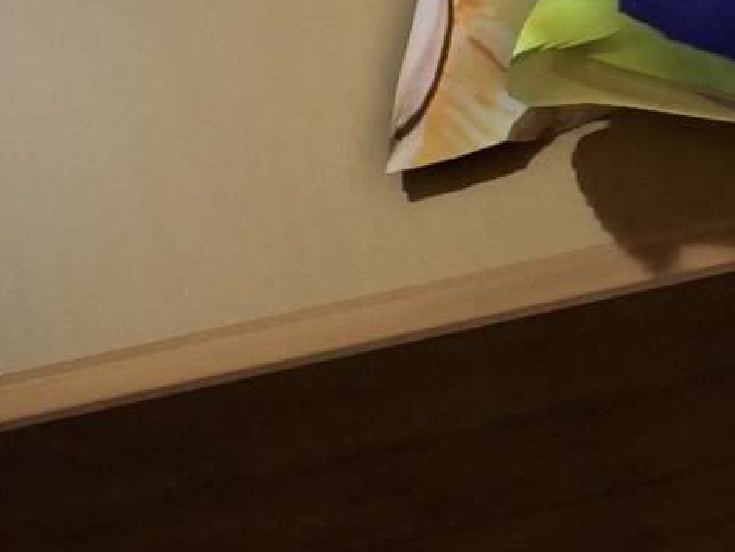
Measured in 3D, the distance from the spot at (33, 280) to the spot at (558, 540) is 0.80 m.
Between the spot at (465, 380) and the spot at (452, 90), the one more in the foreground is the spot at (452, 90).
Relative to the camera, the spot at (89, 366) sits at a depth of 0.44 m.
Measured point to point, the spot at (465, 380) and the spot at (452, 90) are 0.80 m apart.
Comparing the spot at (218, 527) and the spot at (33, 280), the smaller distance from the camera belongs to the spot at (33, 280).
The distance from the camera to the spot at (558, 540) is 1.20 m.
